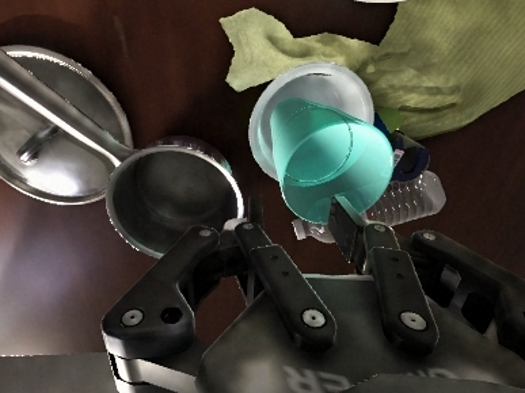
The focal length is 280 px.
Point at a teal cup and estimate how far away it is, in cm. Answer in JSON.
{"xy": [353, 148], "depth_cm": 27.0}
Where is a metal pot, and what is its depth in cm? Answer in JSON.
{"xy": [140, 209], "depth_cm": 38.1}
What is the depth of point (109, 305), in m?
0.511
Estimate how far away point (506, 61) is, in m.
0.296
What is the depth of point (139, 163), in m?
0.367
